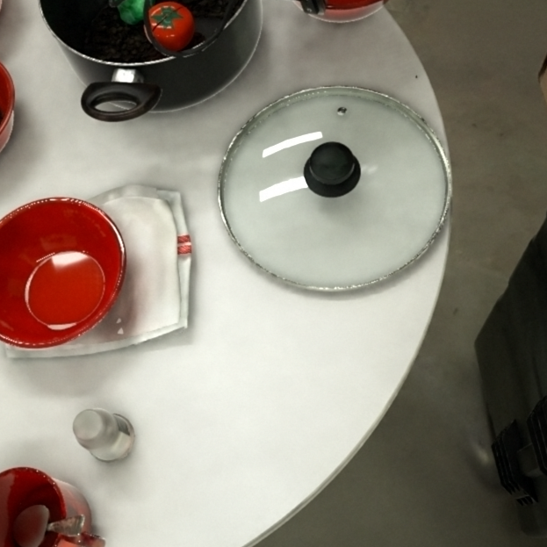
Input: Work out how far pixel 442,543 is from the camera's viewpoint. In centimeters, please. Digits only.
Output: 130.4
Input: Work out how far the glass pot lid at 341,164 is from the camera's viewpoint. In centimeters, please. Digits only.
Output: 71.9
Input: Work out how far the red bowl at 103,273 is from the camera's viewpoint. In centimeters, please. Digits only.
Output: 75.7
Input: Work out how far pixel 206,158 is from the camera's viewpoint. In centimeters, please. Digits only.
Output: 80.7
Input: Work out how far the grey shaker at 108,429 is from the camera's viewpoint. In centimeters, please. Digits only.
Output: 63.6
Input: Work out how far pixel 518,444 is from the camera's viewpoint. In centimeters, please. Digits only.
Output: 111.0
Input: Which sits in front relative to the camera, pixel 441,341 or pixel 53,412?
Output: pixel 53,412
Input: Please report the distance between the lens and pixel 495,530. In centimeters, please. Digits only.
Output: 130.4
